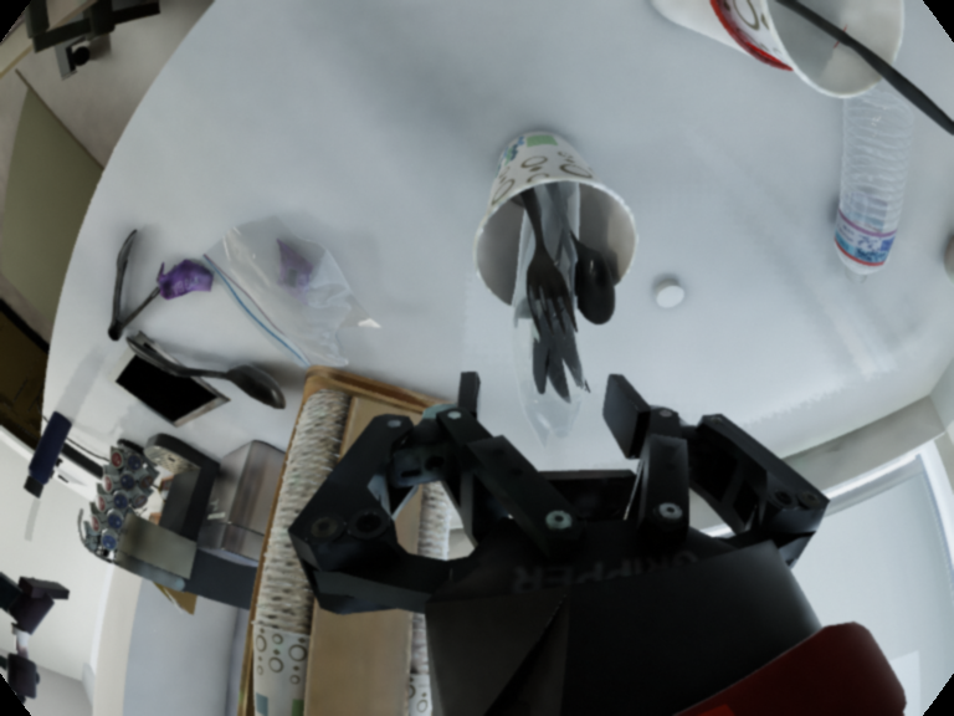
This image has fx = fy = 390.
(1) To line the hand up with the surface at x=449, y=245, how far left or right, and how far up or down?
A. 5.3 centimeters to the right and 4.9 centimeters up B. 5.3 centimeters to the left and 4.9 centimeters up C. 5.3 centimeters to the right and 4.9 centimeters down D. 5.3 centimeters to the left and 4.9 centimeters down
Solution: B
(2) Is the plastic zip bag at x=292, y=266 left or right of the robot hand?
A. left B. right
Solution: A
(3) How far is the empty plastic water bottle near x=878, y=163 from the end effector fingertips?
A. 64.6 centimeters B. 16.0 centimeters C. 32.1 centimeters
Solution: C
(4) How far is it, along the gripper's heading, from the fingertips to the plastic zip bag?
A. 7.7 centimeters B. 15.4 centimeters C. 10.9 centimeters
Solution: B
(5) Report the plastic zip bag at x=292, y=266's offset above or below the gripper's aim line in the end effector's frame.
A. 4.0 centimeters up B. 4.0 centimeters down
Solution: A
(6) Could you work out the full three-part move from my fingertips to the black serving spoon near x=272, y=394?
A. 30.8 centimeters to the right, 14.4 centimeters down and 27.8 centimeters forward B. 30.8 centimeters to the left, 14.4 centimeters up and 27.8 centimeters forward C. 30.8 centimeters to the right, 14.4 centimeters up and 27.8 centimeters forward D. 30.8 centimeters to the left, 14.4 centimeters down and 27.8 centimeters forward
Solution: D
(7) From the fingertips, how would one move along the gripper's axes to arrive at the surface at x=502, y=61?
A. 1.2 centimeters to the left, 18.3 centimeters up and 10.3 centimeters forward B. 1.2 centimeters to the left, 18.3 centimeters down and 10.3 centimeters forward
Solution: A
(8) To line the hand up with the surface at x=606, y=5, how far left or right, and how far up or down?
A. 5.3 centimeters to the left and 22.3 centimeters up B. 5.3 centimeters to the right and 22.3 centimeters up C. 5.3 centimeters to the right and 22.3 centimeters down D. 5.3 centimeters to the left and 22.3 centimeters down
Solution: B
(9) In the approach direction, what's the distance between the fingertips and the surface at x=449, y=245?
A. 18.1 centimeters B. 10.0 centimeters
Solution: A
